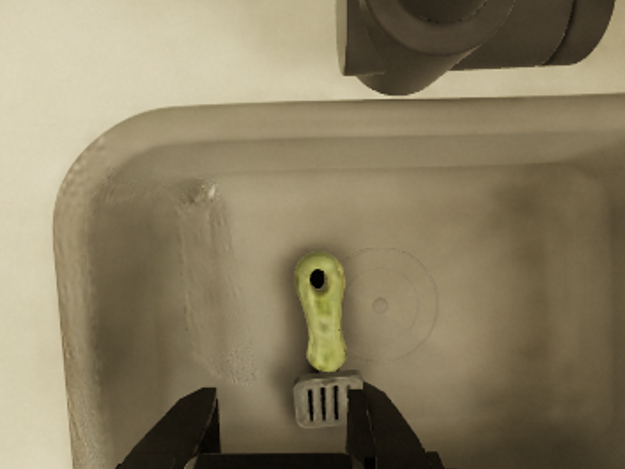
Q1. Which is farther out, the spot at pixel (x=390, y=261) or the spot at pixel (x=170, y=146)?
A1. The spot at pixel (x=390, y=261).

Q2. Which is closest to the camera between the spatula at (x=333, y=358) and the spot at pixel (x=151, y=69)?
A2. The spot at pixel (x=151, y=69).

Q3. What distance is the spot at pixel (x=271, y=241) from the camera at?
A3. ~22.5 centimetres.

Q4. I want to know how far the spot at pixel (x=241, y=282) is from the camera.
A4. ~22.7 centimetres.

